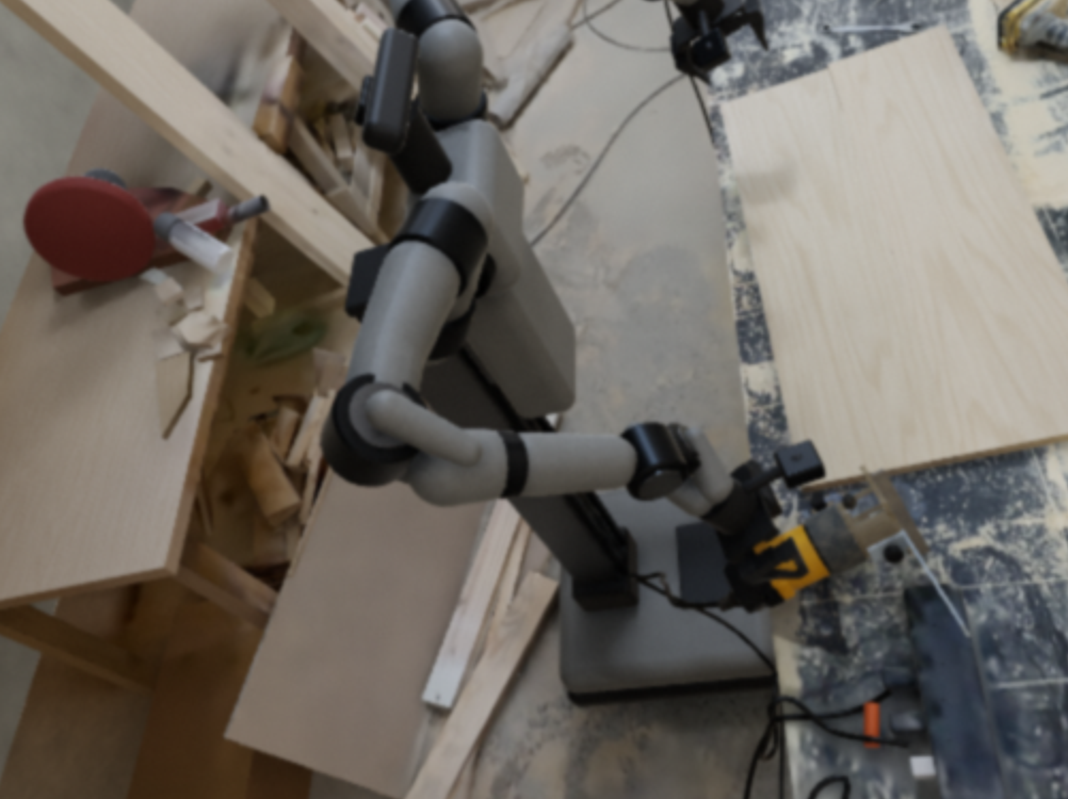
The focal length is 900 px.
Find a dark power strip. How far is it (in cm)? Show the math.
Location: (956, 678)
Endpoints: (889, 716), (984, 696)
Size in pixels = sqrt((984 - 889)**2 + (716 - 696)**2) = 97 px
Actual size ~ 9.5 cm
Depth = focal length * actual size / size in pixels = 900 * 9.5 / 97 = 88.1 cm
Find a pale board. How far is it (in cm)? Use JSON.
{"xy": [879, 420], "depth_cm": 114.7}
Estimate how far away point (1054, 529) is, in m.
1.015
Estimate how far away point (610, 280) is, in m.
2.743
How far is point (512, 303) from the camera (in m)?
1.143
